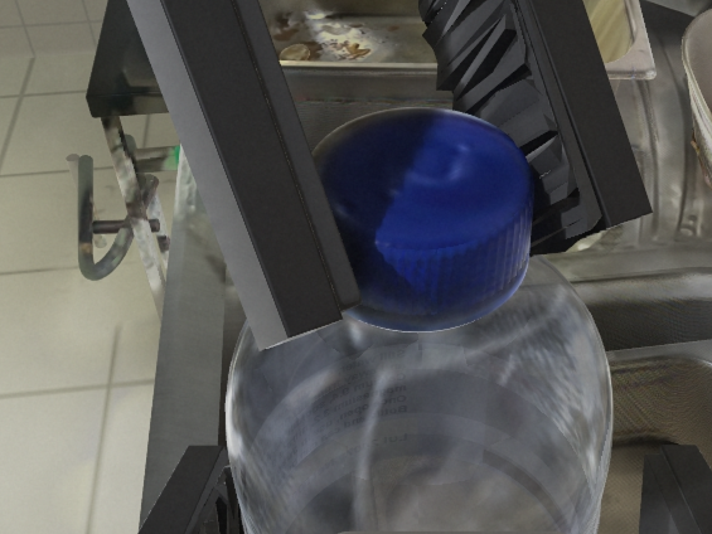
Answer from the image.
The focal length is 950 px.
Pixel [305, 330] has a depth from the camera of 4.2in.
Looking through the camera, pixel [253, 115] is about 4.2in away.
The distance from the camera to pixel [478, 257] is 4.5in.
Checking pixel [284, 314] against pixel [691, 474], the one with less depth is pixel [284, 314].
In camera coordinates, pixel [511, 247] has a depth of 4.6in.
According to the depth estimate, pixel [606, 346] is 25.9in from the camera.
